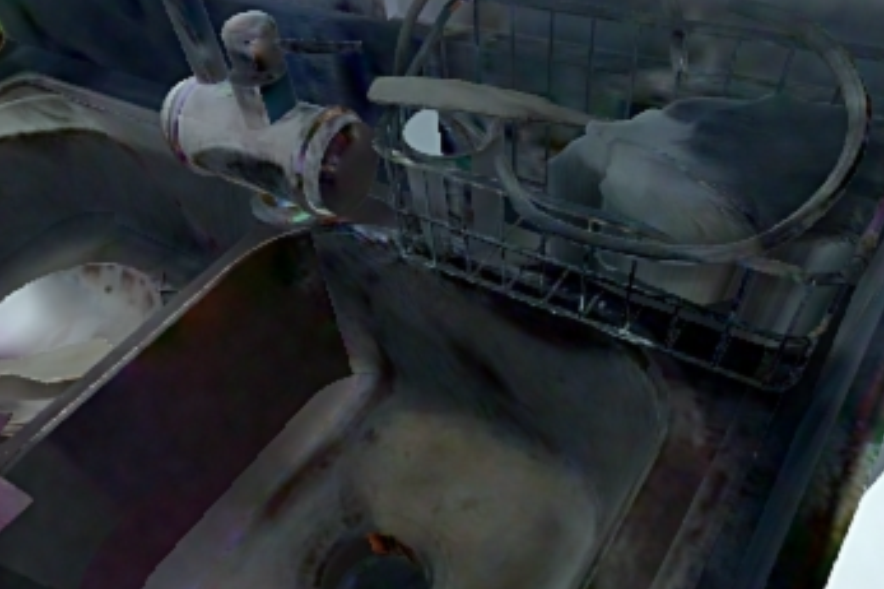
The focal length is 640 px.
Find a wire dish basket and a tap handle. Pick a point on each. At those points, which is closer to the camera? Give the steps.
Wire dish basket: pixel (813, 34), depth ~ 27.6 cm
Tap handle: pixel (263, 47), depth ~ 38.2 cm
Depths: 27.6 < 38.2
Closer: wire dish basket
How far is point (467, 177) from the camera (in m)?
0.339
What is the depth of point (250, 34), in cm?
37.6
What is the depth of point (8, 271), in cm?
71.0
